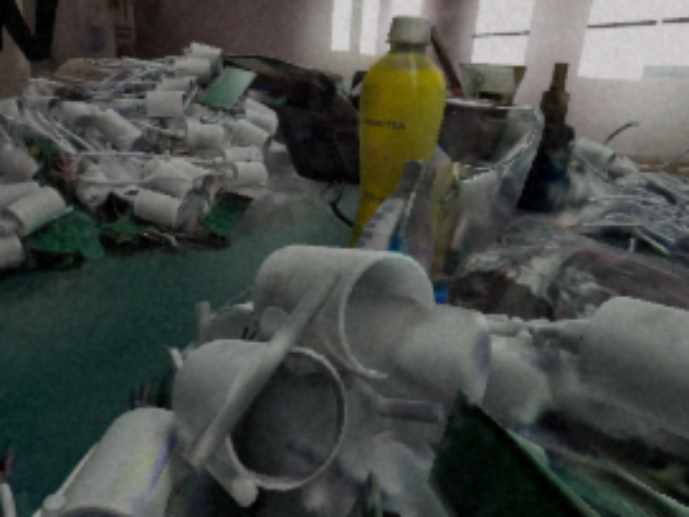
Given pixel (505, 155) and pixel (583, 427), return the one closer to the camera. Return JSON.
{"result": "pixel (583, 427)"}

What distance is pixel (634, 366) from the camera at, in mm? Return JSON.
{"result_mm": 117}

How far is pixel (8, 112) from where the picture was taken, in mm? Return JSON.
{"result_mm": 472}

What is the distance between the camera and pixel (540, 513), in mm? Return JSON.
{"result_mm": 77}

Work out how far pixel (464, 386) is from the camera's viewpoint. In mm, please. Return JSON.
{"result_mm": 115}

depth from camera for pixel (548, 160)
In mm, please. Return JSON.
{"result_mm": 681}

